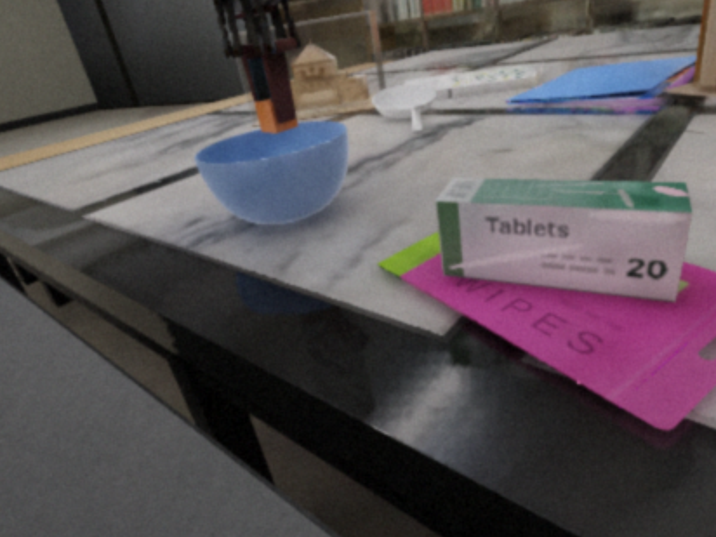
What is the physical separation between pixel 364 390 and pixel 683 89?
702 millimetres

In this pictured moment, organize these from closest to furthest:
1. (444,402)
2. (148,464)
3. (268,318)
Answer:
(148,464) < (444,402) < (268,318)

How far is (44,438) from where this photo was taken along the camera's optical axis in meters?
0.210

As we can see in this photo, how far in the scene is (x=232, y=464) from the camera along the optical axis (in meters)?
0.178

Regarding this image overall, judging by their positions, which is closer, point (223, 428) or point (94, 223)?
point (223, 428)

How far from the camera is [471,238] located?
0.915 ft

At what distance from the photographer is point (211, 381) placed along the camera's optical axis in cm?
40.6

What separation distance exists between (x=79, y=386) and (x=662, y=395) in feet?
0.888

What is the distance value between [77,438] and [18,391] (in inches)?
2.52

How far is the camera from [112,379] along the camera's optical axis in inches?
9.38

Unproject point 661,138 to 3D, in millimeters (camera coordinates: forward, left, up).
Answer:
(499, -343, 147)

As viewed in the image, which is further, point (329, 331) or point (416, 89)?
point (416, 89)

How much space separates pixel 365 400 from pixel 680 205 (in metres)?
0.183

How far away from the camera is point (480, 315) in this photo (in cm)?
26.4

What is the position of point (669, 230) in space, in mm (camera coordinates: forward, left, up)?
(223, -156, 19)

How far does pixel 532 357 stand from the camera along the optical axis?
0.237m

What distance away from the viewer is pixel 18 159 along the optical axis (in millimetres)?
1396

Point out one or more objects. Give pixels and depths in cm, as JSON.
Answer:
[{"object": "blue folder", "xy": [572, 84], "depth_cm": 79.0}, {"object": "pink package", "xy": [652, 336], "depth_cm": 22.5}, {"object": "blue bowl", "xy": [285, 172], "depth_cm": 39.3}, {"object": "white round utensil", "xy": [417, 99], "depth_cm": 86.0}, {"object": "green white tablet box", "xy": [640, 251], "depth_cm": 23.5}]
